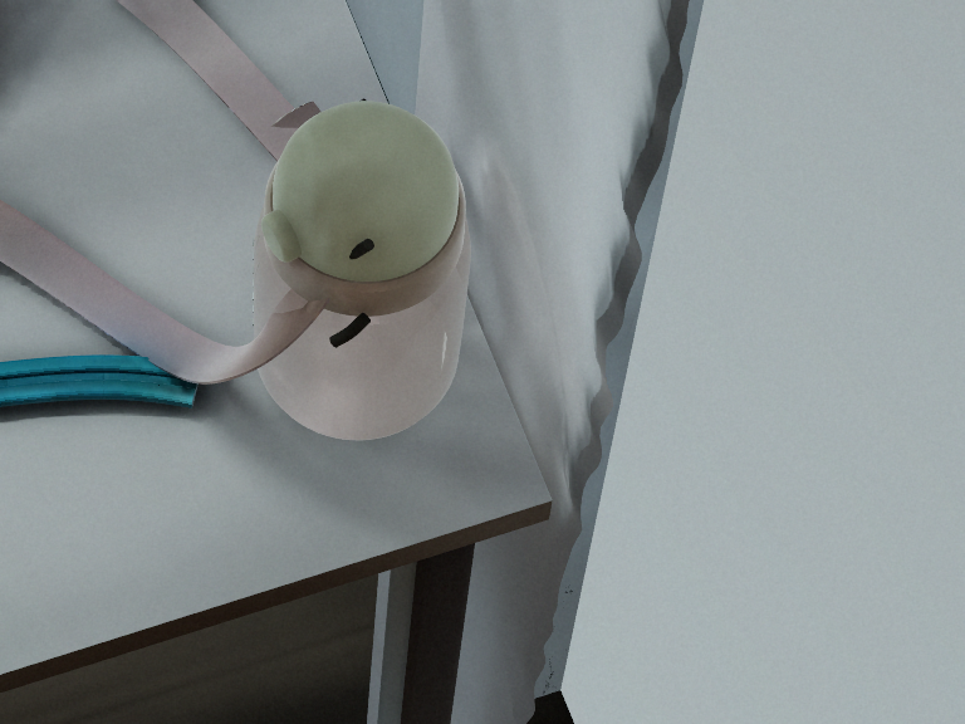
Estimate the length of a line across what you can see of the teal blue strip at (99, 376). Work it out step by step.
Physical size ~ 2.1 cm
Opposite edges: (99, 354), (99, 399)
Size in pixels = 399 - 354 = 45 px
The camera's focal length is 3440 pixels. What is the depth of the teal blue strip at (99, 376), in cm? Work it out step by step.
Distance = focal length * physical size / size in pixels = 3440 * 2.1 / 45 = 160.5 cm
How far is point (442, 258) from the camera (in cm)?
144.1
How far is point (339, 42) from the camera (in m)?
1.653
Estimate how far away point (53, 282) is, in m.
1.575
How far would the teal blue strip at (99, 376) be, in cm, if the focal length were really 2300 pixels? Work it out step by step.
Distance = focal length * physical size / size in pixels = 2300 * 2.1 / 45 = 107.3 cm
